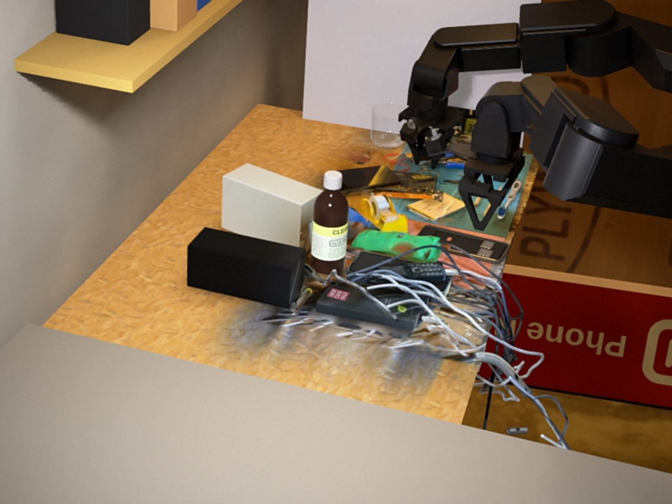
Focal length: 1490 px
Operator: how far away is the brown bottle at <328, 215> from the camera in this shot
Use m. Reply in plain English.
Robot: The z-distance from the camera to the brown bottle at <328, 215> is 2.33 m.
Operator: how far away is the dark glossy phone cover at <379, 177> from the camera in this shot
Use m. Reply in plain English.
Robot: The z-distance from the camera to the dark glossy phone cover at <379, 177> is 2.68 m.
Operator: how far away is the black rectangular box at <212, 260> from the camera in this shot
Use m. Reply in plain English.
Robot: The z-distance from the camera to the black rectangular box at <212, 260> is 2.29 m.
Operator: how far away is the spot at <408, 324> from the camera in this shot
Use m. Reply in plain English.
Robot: The z-distance from the camera to the spot at <408, 324> is 2.25 m.
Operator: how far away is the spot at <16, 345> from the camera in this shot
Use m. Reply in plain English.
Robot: The z-distance from the camera to the spot at <16, 345> is 2.10 m.
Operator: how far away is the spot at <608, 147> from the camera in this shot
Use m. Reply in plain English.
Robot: The z-distance from the camera to the spot at <608, 147> is 1.84 m.
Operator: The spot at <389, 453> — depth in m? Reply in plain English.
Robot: The camera's distance to the spot at <389, 453> comes out to 1.93 m.
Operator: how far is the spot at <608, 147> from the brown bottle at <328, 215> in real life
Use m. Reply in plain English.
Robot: The estimated distance from the spot at <608, 147> to the brown bottle at <328, 215> is 0.60 m.
